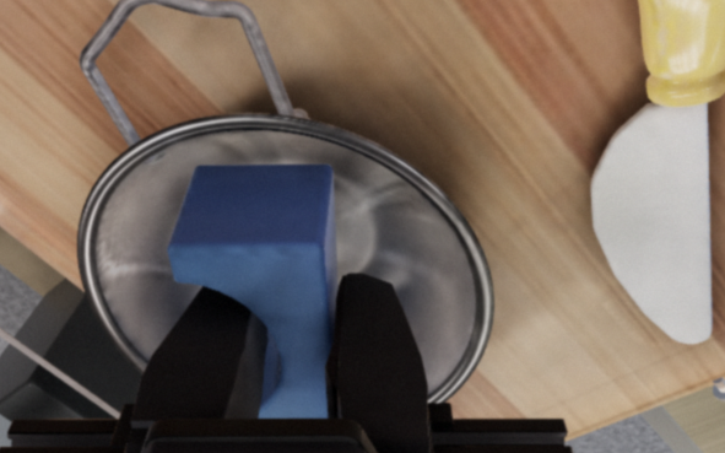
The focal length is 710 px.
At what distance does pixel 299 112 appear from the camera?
0.143 meters

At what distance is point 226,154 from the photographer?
0.171m

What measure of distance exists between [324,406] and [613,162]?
84 millimetres

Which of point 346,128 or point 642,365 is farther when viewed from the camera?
point 642,365

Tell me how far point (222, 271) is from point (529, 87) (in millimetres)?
79

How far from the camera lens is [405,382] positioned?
12.2cm

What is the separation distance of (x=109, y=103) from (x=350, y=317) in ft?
0.208

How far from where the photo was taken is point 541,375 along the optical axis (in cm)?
20.8

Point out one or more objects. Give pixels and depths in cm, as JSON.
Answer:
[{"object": "toy knife", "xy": [663, 253], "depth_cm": 17.2}]

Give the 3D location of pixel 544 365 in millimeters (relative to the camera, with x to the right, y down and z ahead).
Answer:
(53, 40, 206)

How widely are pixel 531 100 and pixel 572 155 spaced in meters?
0.017

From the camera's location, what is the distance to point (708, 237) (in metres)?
0.166

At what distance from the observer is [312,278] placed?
0.438 feet

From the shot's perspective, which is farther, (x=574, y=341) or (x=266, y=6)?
(x=574, y=341)

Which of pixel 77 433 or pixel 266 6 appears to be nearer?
pixel 77 433

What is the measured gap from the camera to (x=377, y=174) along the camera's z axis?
6.68 inches

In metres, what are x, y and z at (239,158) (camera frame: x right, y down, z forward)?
(-0.030, -0.016, 0.173)

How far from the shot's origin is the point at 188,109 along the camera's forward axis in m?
0.172
